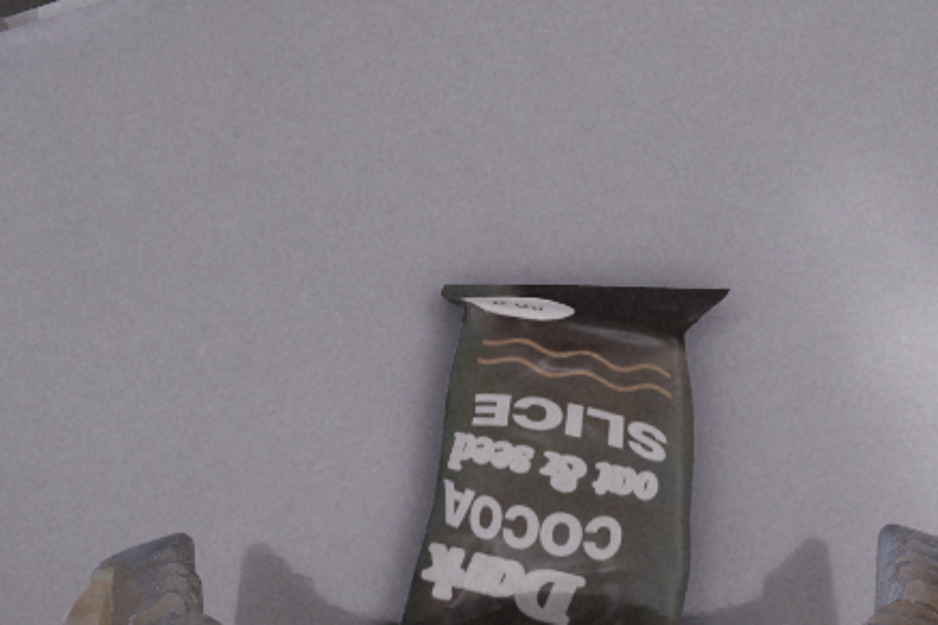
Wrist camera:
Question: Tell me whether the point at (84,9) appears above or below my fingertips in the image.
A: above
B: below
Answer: A

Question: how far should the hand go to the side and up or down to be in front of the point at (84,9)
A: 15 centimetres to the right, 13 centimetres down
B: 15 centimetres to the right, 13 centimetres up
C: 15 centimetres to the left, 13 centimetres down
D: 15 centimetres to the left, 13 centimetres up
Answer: D

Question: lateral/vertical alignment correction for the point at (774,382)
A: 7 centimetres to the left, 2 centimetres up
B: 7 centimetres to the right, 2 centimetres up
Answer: B

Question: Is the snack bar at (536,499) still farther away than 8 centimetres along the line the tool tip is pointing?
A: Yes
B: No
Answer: B

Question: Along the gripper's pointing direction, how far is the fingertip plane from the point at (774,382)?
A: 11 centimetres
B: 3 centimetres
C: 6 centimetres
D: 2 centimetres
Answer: C

